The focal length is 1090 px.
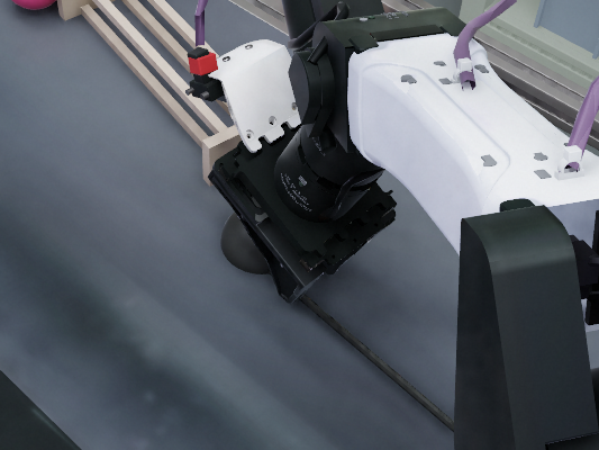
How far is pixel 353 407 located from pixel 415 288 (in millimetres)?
113

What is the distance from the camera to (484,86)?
46.6cm

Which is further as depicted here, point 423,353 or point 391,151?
point 423,353

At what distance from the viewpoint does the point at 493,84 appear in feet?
1.553

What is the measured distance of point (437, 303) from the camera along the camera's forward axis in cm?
80.0

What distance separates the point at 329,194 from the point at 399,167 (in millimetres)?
167

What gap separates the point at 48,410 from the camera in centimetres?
72.8

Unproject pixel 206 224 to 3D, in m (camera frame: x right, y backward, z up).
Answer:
(-0.072, -0.836, 0.000)

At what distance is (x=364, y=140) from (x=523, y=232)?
0.590 ft

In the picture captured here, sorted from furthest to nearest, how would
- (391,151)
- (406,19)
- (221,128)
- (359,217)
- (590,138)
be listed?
(590,138) → (221,128) → (359,217) → (406,19) → (391,151)

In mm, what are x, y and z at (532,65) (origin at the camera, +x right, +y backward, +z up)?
(207, -968, 141)

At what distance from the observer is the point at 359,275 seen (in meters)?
0.813

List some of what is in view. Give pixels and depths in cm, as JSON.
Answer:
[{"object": "wooden rack", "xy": [220, 141], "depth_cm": 83.1}, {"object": "dark ladle", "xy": [372, 356], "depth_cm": 76.1}]

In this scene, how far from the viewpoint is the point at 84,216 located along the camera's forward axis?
835mm

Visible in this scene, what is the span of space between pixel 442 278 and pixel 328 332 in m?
0.100

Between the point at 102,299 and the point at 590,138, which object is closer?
the point at 102,299

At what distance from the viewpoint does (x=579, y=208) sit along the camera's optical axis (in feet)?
1.433

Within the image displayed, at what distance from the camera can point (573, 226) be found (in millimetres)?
443
